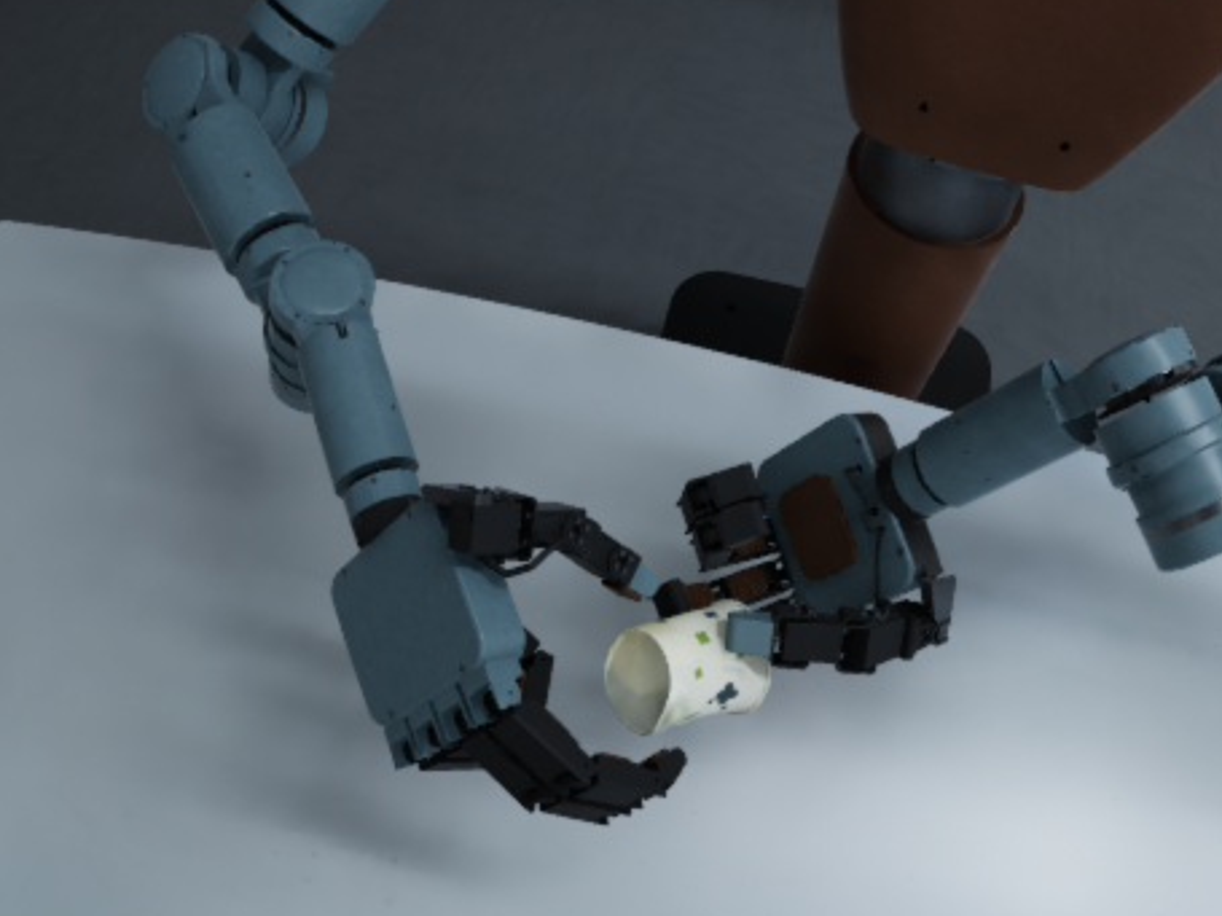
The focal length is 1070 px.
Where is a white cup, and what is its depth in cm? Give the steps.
Location: (656, 667)
Edge pixels: (669, 618), (699, 716)
Size in pixels = √((699 - 669)² + (716 - 618)²) = 102 px
Physical size ≈ 5.7 cm
Distance = focal length · physical size / size in pixels = 1070 · 5.7 / 102 = 59.8 cm
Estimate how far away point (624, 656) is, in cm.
58.6
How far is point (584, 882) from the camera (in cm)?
76.4
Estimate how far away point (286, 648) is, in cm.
78.0
